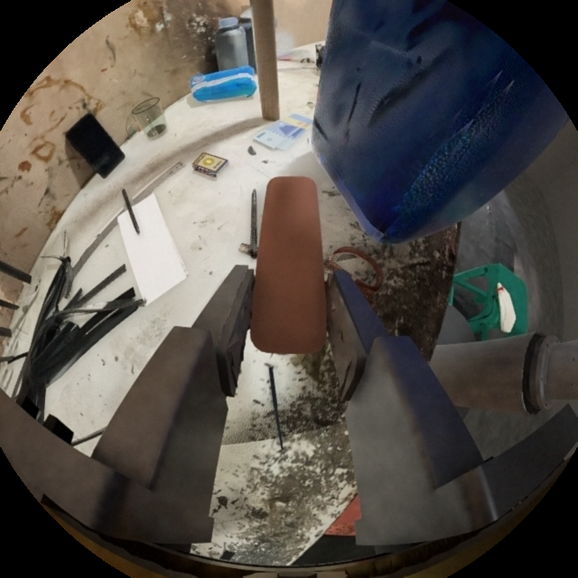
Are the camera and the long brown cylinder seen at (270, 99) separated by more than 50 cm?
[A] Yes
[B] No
B

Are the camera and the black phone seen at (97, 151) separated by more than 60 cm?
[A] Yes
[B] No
B

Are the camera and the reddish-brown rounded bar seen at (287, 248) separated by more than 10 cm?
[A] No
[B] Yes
A

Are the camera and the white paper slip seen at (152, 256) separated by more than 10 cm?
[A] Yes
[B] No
A

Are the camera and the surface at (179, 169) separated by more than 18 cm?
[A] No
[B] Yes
B

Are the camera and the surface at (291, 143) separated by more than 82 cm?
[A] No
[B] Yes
A

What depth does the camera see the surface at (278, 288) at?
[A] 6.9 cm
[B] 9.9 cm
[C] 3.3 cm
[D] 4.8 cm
A

